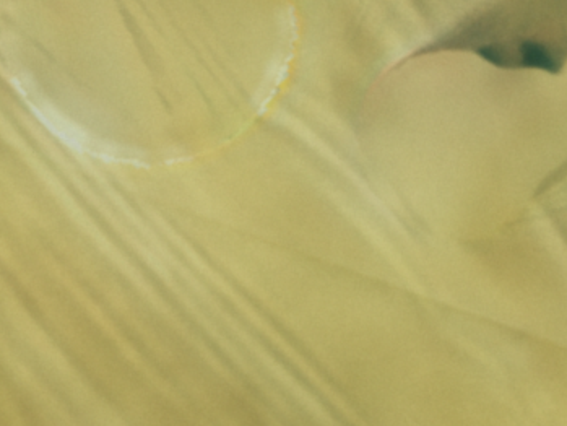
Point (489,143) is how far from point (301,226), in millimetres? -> ~81 millimetres
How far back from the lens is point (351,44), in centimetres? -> ~37.9 centimetres
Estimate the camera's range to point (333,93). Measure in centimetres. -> ~37.6 centimetres
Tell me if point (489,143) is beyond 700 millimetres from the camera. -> no
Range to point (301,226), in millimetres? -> ~368 millimetres
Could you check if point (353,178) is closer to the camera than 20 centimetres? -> no
